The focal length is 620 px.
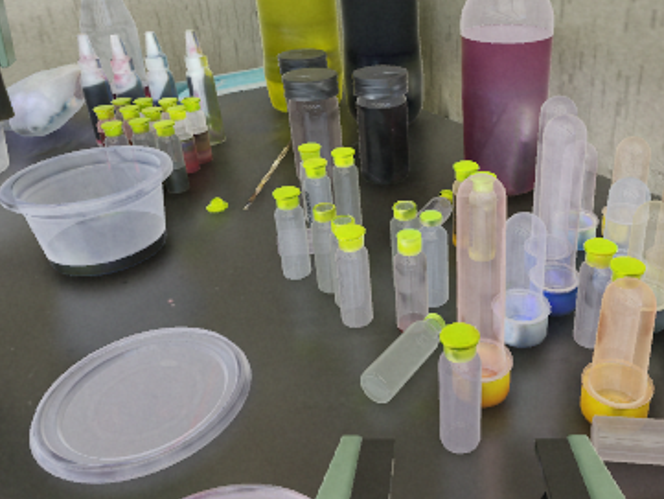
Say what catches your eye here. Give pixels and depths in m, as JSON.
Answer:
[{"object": "black jar", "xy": [385, 139], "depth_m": 0.499}, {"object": "translucent lid", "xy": [118, 429], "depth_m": 0.317}, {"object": "test tube", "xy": [475, 302], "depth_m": 0.268}]

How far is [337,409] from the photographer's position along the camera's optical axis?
0.31 m

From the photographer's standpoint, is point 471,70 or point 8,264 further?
point 8,264

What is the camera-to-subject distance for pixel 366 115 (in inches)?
19.39

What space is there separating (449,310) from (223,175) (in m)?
0.28

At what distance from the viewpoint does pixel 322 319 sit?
14.63 inches

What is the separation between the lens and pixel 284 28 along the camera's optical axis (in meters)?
0.65

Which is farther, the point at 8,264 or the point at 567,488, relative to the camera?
the point at 8,264

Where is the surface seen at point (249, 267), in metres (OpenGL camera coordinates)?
(-0.051, -0.011, -0.430)

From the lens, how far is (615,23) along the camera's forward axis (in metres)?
0.44

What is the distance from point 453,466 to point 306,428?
0.07 meters

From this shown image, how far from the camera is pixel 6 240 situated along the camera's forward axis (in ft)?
1.64

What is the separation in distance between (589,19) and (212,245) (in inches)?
13.52

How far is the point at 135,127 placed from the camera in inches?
20.89

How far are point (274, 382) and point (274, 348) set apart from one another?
0.086 ft

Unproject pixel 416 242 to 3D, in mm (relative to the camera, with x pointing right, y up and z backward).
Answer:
(46, 4, -320)

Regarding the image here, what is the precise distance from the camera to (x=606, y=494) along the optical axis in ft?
0.38
